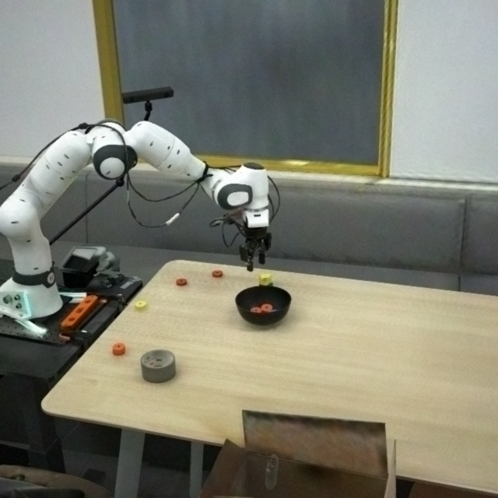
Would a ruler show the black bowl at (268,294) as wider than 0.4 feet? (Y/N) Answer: Y
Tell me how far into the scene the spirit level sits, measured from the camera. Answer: It's about 8 feet away.
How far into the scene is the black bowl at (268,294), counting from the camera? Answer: Its depth is about 8 feet.
